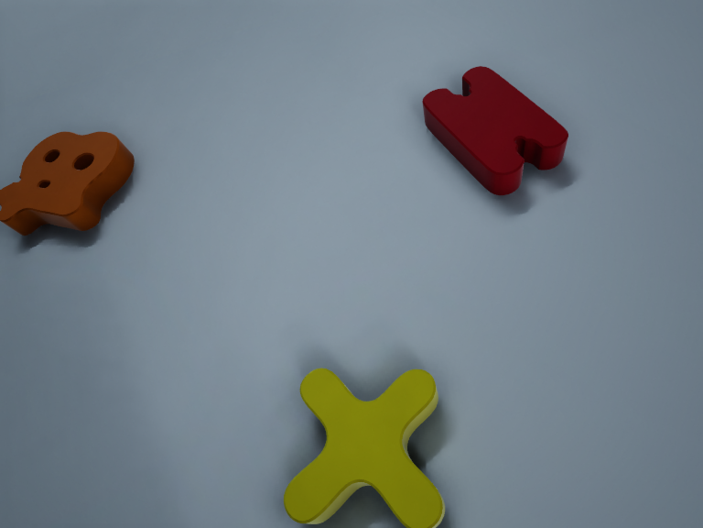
The distance between the lens and point (156, 192) is fourteen centimetres.
From the viewpoint of this photo, point (390, 290) is ten centimetres away.
Looking through the camera, point (610, 289) is about nine centimetres away.
Measured from the camera, point (333, 449) is eight centimetres away.
Measured point to point, point (459, 330) and point (333, 449) are three centimetres apart.
Seen from the camera, point (452, 296) lies at a depth of ten centimetres.
Between point (156, 192) and point (418, 274), the distance is eight centimetres.
Point (459, 330) appears at a camera distance of ten centimetres.
